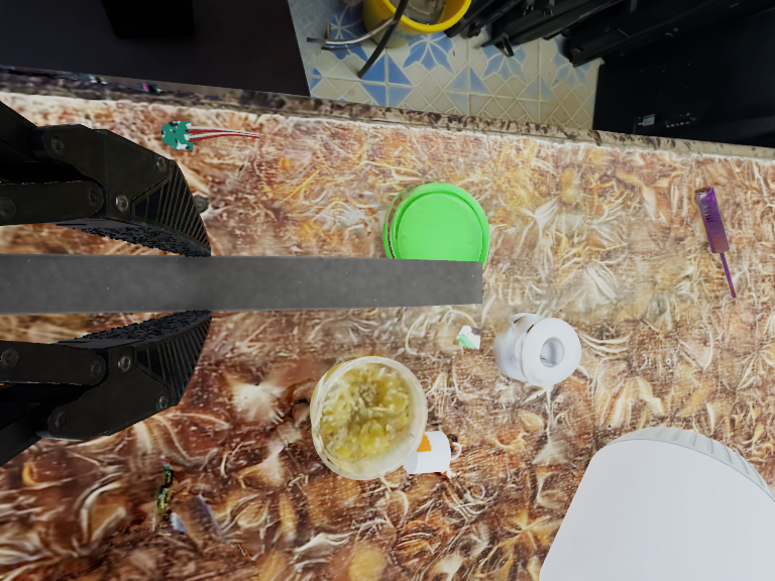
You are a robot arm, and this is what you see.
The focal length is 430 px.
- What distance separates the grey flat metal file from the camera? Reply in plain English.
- Approximately 8.6 inches.
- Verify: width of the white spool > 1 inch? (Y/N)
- Y
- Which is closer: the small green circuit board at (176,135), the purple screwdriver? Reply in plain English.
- The small green circuit board is closest.
